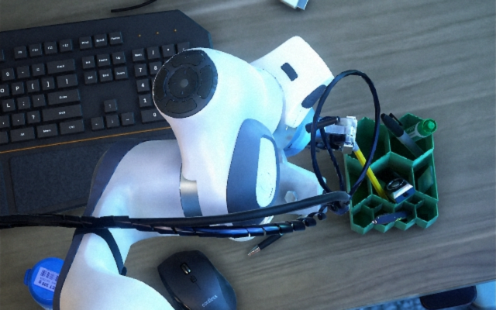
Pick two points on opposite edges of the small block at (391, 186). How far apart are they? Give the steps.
True size ≈ 2.8 cm
Edge pixels: (385, 193), (401, 177)
Size in pixels = √((401 − 385)² + (193 − 177)²) = 23 px
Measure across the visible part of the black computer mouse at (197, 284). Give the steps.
True size ≈ 6.7 cm
Edge pixels: (171, 298), (221, 273)
Size in pixels = √((221 − 171)² + (298 − 273)²) = 56 px
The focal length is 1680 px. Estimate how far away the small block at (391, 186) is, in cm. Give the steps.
Depth = focal length × true size ÷ size in pixels = 1680 × 2.8 ÷ 23 = 204.5 cm
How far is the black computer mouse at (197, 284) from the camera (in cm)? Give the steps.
Depth = focal length × true size ÷ size in pixels = 1680 × 6.7 ÷ 56 = 201.0 cm
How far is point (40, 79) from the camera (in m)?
2.05
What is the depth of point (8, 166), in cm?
204.3
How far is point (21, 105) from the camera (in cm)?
204.3
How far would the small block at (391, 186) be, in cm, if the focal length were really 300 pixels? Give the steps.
Depth = focal length × true size ÷ size in pixels = 300 × 2.8 ÷ 23 = 36.5 cm
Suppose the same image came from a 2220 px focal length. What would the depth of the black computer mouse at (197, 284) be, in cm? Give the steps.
Depth = focal length × true size ÷ size in pixels = 2220 × 6.7 ÷ 56 = 265.6 cm
